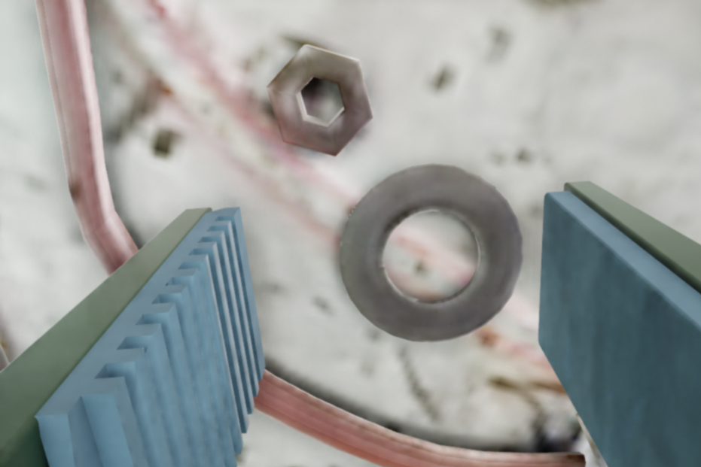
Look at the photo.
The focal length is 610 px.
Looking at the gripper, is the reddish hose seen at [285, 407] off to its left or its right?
From what I can see, left.
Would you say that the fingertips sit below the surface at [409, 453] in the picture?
No.
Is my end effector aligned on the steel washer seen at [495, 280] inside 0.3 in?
No
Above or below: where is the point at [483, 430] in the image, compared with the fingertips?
The point at [483, 430] appears below the fingertips in the image.
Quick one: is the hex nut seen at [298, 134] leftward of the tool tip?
Yes
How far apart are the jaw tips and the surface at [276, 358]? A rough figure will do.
The surface at [276, 358] is 3 cm away.
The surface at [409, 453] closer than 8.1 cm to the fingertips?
Yes
